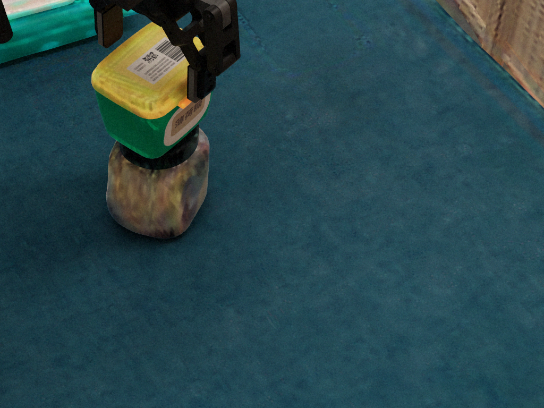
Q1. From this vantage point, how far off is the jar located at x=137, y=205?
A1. 112.0 cm.

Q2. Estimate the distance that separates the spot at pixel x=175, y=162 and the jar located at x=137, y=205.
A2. 5.8 cm.

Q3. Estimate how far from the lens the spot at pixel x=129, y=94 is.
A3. 102.2 cm.

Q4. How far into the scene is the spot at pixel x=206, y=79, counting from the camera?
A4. 101.2 cm.

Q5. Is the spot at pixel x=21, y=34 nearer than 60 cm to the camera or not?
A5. No.

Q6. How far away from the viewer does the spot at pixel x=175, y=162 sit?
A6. 108.8 cm.

